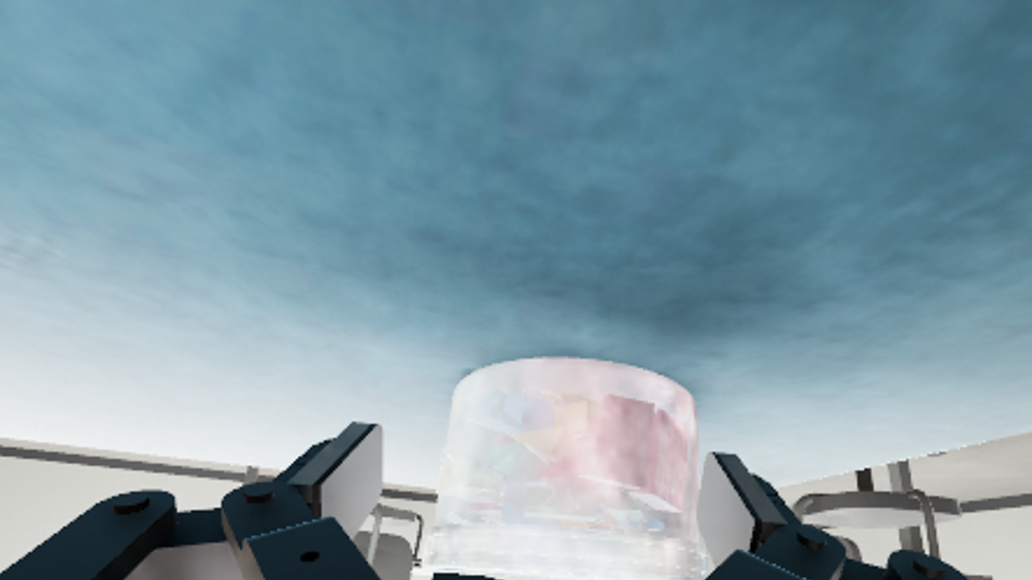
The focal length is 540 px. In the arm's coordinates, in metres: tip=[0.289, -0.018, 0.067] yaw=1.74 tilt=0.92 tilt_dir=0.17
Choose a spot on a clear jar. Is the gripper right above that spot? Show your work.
Clear jar: pixel (602, 476)
Spot straight below the gripper: (554, 334)
Offset right in the image ~ 0.017 m
Offset up in the image ~ -0.012 m
Image right, in the arm's axes = (cos(yaw), sin(yaw)) = (cos(1.74), sin(1.74)) = (-0.168, 0.986)
Image up, in the arm's axes = (-sin(yaw), cos(yaw)) = (-0.986, -0.168)
Move = offset right * image right + offset up * image up = 0.017 * (-0.168, 0.986) + (-0.012) * (-0.986, -0.168) = (0.009, 0.019) m
Goal = tip + move = (0.289, -0.018) + (0.009, 0.019) = (0.298, 0.001) m
Length of the move = sqrt(0.009**2 + 0.019**2) = 0.021 m
Lined up (within 0.02 m)? 0.021 >= 0.02, so no
